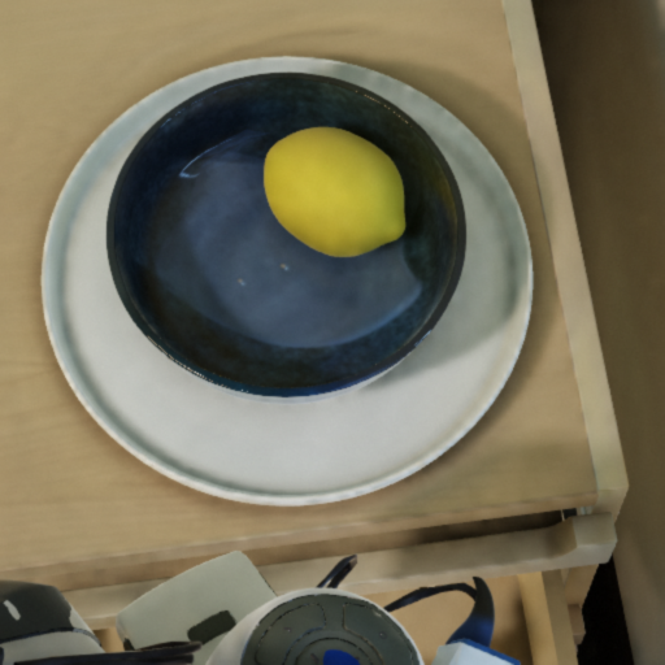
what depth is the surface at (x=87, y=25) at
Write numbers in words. Four feet
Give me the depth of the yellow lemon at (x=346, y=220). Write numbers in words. Four feet
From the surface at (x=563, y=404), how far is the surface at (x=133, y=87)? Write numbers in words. One foot
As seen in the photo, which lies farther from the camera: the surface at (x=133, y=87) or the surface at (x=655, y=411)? The surface at (x=655, y=411)
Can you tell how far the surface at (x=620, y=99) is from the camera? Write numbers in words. Five feet
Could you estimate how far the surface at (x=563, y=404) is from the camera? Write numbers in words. Four feet
